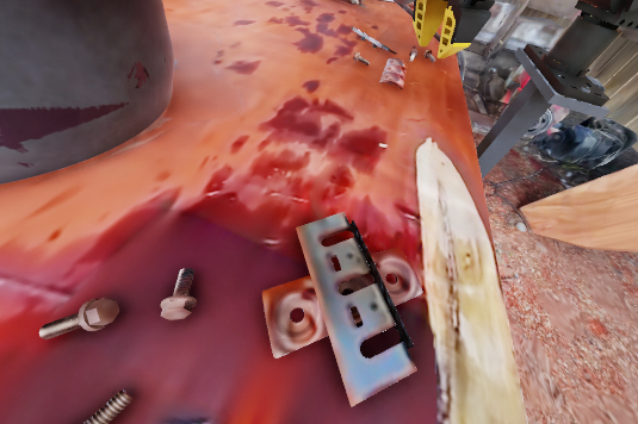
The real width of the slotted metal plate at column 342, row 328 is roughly 3.2 centimetres.
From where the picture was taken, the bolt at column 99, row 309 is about 8.6 centimetres away.
